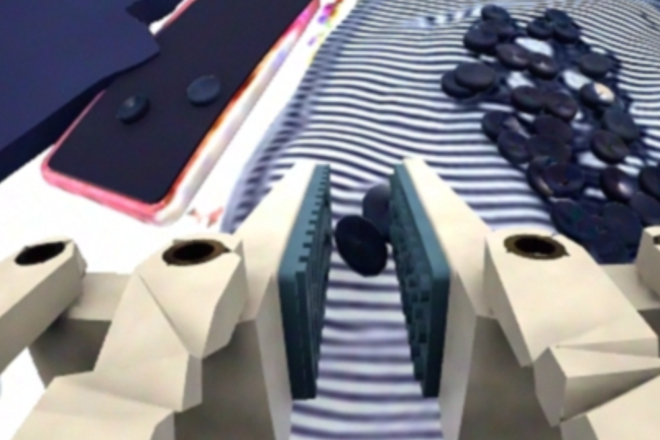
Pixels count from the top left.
Measure how far the navy jacket located at (9, 69) sits above or below the gripper's centerline in the wrist view. Report lengths in centimetres. Leave out the unit. Use signs: + is down. -4.6
In gripper-forward terms, how far away is the phone located at (112, 173) from the tips (centimetres)? Leave out the unit. 5.0
Figure out whether the navy jacket located at (9, 69) lies left or right of the hand. left
If you want to line up with the phone located at (112, 173), is it a left or a right move? left
